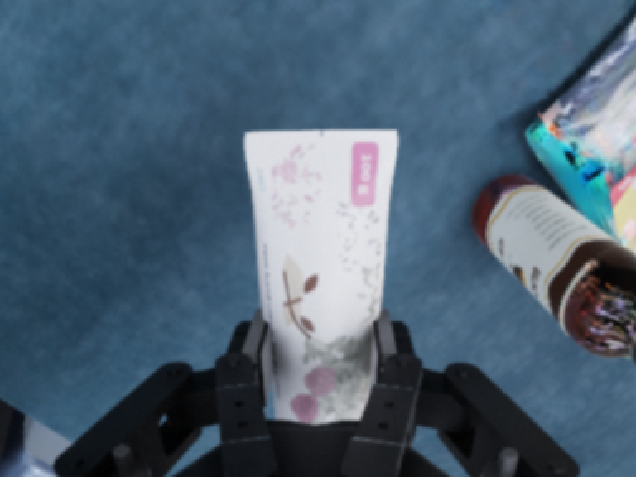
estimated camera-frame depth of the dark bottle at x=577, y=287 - 27.9 cm
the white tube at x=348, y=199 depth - 18.3 cm
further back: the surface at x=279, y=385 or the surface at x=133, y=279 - the surface at x=133, y=279
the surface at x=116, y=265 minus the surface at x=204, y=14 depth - 5.9 cm
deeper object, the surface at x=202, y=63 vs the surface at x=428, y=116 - the surface at x=428, y=116
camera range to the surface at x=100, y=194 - 33.1 cm
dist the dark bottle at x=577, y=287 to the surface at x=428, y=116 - 15.2 cm
